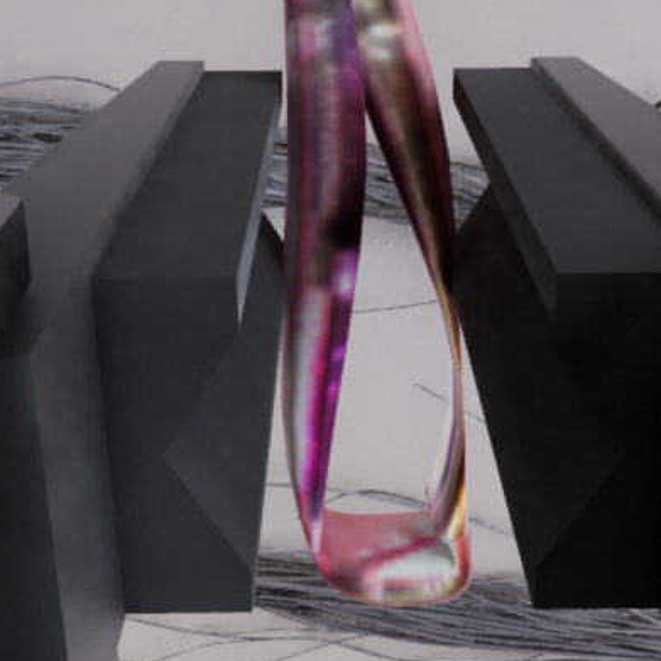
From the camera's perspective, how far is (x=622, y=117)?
8.5 centimetres

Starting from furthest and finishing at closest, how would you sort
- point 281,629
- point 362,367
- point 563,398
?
1. point 281,629
2. point 362,367
3. point 563,398

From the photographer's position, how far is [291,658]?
25.6cm

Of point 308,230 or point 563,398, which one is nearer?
point 563,398

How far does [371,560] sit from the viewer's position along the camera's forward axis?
120 millimetres

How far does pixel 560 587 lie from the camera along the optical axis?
6.5 centimetres

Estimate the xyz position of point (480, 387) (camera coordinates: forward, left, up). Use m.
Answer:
(0.089, -0.012, -0.005)

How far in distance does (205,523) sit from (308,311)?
45 mm

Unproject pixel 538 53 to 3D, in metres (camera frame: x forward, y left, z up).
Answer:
(0.200, -0.037, 0.049)

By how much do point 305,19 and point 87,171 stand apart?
3.3 cm

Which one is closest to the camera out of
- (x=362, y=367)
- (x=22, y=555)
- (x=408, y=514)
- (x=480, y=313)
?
(x=22, y=555)

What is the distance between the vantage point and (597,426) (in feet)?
0.217

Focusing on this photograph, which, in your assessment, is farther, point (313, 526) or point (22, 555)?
point (313, 526)

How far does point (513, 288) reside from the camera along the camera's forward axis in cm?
9.1

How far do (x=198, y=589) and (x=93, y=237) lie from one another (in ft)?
0.069

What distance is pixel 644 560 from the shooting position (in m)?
0.065

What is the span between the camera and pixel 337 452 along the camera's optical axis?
0.766ft

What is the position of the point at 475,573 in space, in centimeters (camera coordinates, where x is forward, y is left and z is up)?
(24.6, -3.2, -5.3)

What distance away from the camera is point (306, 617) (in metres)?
0.249

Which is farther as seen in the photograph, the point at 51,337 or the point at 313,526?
the point at 313,526

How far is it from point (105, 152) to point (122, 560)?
0.093 ft

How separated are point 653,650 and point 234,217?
212 millimetres
